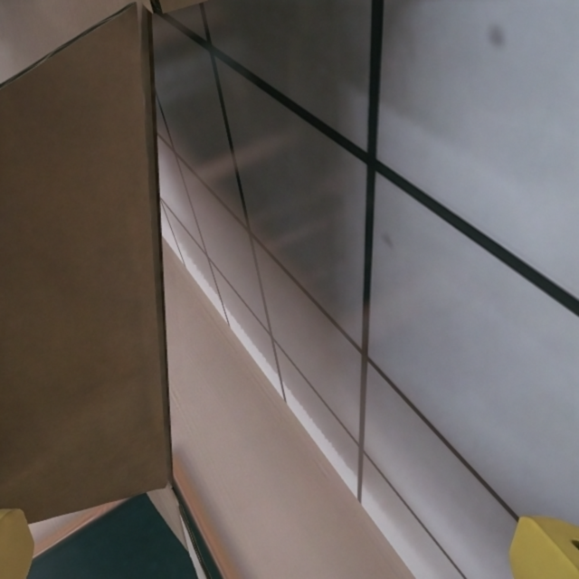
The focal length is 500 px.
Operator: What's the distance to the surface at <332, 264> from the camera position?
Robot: 19.9 centimeters
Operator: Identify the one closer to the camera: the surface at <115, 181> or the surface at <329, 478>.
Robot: the surface at <115, 181>
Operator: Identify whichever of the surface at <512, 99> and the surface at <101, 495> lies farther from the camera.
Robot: the surface at <101, 495>
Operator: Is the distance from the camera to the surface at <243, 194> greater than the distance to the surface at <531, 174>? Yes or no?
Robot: yes
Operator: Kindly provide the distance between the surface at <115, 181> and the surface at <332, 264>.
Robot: 11.5 centimeters
